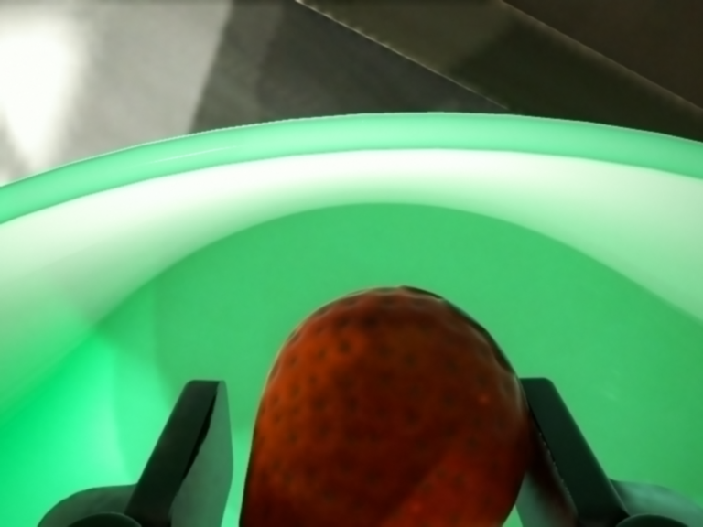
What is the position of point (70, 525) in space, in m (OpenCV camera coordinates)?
(-0.033, 0.031, 0.076)

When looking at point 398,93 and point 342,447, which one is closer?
point 342,447

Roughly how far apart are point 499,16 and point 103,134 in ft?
0.275

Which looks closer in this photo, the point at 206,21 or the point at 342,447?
the point at 342,447

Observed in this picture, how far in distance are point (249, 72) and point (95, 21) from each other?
28 mm

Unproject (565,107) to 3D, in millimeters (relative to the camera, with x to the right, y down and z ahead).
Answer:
(22, -16, 66)

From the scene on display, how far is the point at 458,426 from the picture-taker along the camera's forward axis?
0.089 metres

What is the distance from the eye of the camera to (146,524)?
8.2cm

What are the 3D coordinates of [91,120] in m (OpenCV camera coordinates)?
(-0.048, -0.027, 0.120)

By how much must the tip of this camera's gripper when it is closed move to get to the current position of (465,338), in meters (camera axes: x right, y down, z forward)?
(0.014, -0.017, -0.025)

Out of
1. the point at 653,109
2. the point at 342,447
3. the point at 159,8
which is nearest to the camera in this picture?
the point at 653,109

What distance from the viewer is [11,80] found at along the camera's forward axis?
117 mm

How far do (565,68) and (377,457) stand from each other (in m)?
0.054

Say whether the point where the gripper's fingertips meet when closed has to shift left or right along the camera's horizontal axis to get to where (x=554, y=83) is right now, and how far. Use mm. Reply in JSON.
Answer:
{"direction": "right", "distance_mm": 17}

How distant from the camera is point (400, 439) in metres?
0.088

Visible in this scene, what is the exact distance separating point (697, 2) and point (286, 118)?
72 mm

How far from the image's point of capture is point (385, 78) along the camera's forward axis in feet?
0.383

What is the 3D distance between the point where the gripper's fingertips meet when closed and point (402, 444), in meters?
0.035

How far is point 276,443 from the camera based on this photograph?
0.093 meters

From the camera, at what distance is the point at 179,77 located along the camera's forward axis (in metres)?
0.117

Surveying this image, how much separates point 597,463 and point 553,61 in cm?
5.7

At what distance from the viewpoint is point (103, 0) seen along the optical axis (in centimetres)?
11.3

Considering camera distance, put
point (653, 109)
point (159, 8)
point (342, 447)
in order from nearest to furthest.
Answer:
point (653, 109) < point (342, 447) < point (159, 8)

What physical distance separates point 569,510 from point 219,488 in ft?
0.178

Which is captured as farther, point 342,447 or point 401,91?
point 401,91

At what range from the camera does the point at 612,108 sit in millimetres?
66
